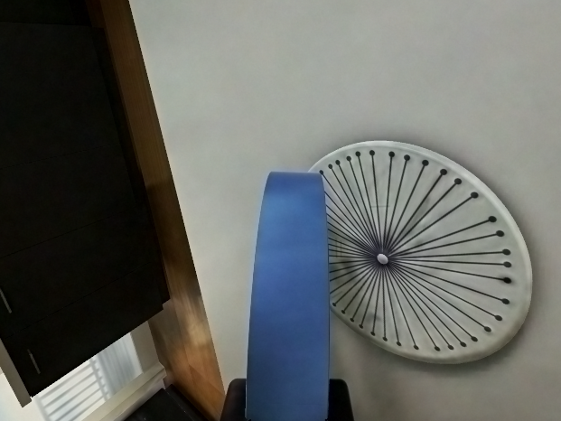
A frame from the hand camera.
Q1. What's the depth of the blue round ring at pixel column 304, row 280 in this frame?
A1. 73 millimetres.

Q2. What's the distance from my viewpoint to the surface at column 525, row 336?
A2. 117 millimetres.

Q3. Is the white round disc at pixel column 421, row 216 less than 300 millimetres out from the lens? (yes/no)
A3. Yes.

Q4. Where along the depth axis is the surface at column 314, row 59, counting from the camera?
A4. 127 millimetres.

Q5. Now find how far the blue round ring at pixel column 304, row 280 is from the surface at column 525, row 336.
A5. 103 millimetres.

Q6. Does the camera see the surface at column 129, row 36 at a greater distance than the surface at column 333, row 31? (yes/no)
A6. Yes.

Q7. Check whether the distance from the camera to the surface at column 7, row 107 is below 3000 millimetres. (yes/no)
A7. Yes.

